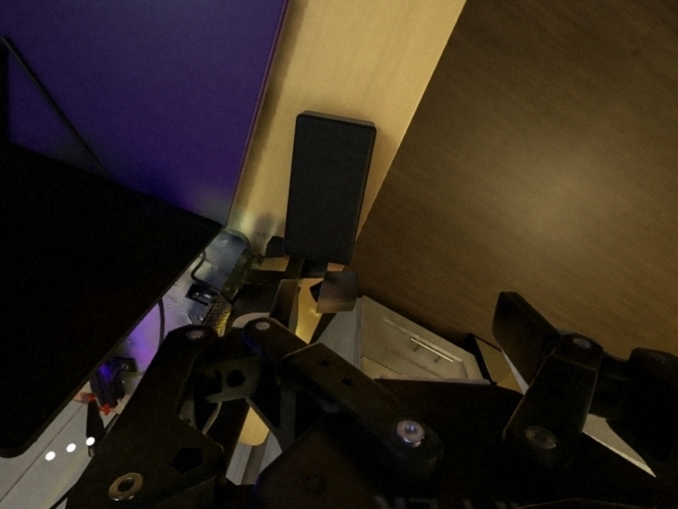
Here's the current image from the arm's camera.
The maximum extent of the black rectangular block is roughly 14.5 centimetres.
The black rectangular block is roughly 7.4 centimetres across.
In camera coordinates, the black rectangular block has a depth of 34.8 centimetres.
